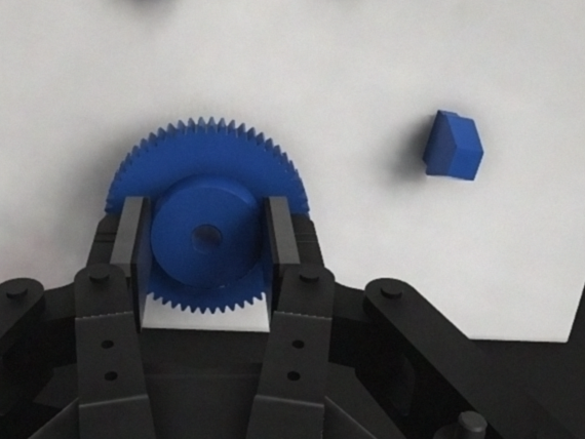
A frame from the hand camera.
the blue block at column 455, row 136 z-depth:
23 cm
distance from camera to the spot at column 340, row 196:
25 cm
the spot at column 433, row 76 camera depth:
24 cm
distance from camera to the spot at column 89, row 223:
25 cm
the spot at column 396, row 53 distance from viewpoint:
23 cm
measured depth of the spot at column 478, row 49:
24 cm
